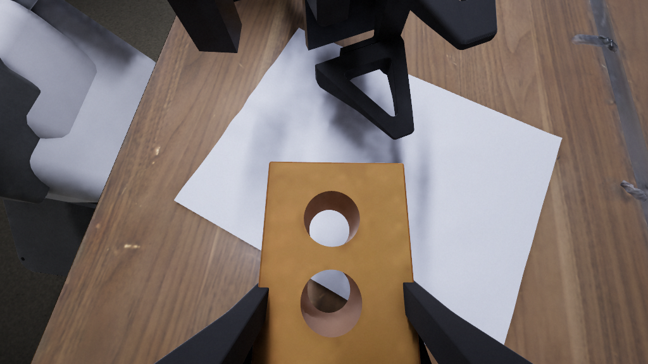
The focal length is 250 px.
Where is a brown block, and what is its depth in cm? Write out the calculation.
Location: (359, 326)
Endpoints: (260, 262), (411, 262)
Apparent span = 411 - 260 = 151 px
Actual span ~ 5.3 cm
Distance from the camera = focal length * actual span / apparent span = 250 * 5.3 / 151 = 8.8 cm
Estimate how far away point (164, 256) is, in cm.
20.4
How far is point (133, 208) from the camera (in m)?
0.21
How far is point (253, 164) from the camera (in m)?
0.23
